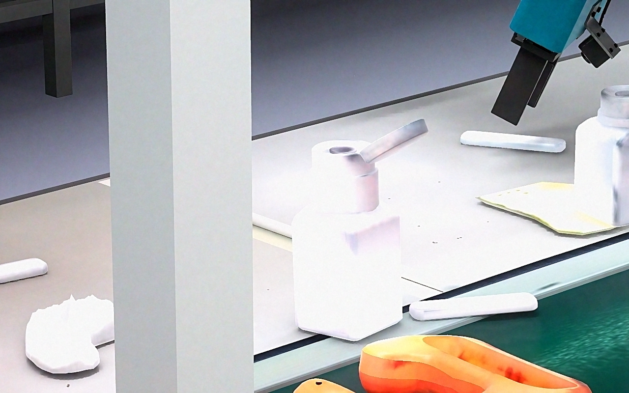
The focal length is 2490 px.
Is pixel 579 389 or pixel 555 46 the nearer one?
pixel 579 389

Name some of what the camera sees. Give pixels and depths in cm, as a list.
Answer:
- white stick (519, 144): 204.3 cm
- white plastic bottle (367, 286): 161.8 cm

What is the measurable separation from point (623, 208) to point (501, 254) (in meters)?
0.105

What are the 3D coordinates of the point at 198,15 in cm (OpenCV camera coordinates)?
(-4.1, -6.3, 87.2)

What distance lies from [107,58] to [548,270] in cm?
90.0

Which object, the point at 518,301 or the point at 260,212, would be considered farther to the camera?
the point at 260,212

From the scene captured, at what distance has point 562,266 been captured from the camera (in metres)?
1.765

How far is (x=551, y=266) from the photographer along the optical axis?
1764 mm

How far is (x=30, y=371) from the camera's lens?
1.584 metres

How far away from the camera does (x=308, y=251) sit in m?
1.625

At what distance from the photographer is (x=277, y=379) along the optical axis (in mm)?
1564

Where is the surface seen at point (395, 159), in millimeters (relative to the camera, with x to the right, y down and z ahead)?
(66, -30, 2021)

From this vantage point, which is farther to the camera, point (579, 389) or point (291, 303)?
point (291, 303)

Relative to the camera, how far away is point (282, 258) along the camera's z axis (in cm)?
179.0

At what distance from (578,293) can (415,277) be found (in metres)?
0.115

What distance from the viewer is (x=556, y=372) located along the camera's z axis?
5.190ft

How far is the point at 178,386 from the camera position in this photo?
0.905 m

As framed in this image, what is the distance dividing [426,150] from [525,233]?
0.226m
